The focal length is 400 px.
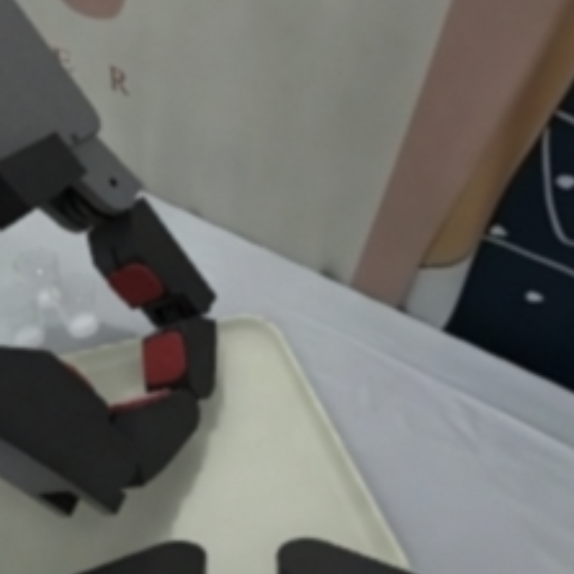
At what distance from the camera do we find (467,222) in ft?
1.058

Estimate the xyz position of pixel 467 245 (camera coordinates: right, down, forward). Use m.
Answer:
(0.137, -0.042, 0.330)

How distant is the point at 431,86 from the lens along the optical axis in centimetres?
27.9

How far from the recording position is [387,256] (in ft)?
1.183

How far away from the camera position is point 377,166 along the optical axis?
0.328m

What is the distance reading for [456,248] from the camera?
33.3 cm

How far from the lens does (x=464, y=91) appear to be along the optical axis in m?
0.275

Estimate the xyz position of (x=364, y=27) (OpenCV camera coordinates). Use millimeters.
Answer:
(52, -195, 278)

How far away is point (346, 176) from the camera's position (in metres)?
0.345

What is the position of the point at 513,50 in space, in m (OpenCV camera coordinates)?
(0.141, -0.158, 0.258)

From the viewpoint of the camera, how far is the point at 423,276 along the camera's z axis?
35.1cm

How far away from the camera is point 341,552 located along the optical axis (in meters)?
0.164
